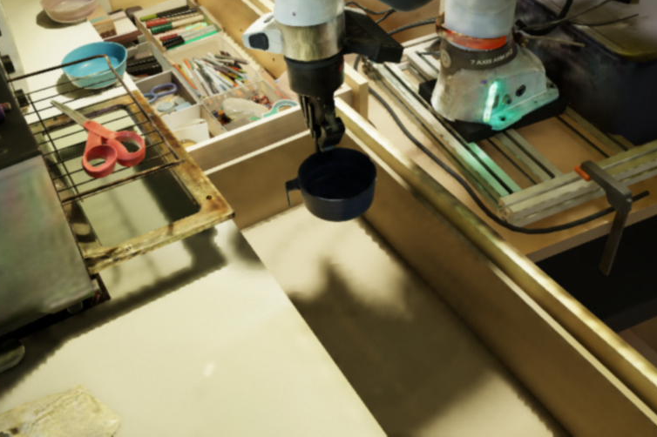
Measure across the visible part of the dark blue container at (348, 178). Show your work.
Real span ≈ 11.2 cm
Opposite edges: (293, 178), (374, 189)
Apparent span = √((374 - 293)² + (189 - 178)²) = 82 px
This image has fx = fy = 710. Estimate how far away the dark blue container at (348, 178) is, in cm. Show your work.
Distance = focal length × real span / apparent span = 710 × 11.2 / 82 = 97.0 cm
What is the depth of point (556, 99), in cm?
125.7
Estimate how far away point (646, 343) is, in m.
1.832
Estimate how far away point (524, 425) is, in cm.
95.7
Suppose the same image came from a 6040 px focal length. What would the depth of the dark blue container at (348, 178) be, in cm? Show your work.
Distance = focal length × real span / apparent span = 6040 × 11.2 / 82 = 825.0 cm
